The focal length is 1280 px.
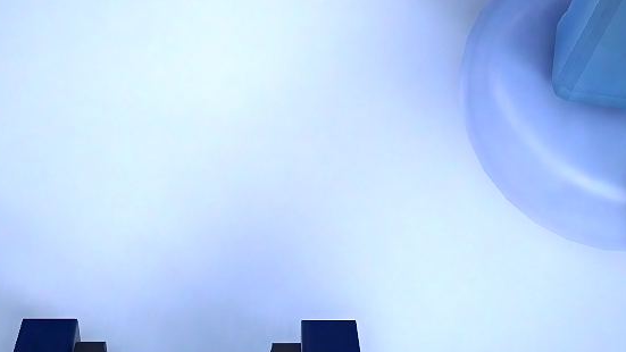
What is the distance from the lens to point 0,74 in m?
0.13

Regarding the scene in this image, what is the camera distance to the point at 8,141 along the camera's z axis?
12.4 centimetres

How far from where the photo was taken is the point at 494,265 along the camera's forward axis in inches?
4.76

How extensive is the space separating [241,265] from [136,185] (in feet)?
0.04

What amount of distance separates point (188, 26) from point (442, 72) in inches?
1.02

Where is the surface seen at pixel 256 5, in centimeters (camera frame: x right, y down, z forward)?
(-0.6, -1.7, 12.9)

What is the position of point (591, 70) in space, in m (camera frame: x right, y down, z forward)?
(0.025, -0.009, 0.116)

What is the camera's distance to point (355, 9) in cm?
12.9

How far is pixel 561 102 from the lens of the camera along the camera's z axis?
123mm

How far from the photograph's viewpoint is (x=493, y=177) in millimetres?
123

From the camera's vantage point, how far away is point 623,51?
11.1cm

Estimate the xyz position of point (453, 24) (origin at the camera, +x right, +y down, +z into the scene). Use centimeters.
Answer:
(1.4, -1.5, 12.8)

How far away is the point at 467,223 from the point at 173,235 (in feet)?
0.09

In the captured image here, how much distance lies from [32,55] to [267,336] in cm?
3.7

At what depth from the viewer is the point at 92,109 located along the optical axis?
125 mm

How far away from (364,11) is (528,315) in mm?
34

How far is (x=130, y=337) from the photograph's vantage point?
0.386 ft
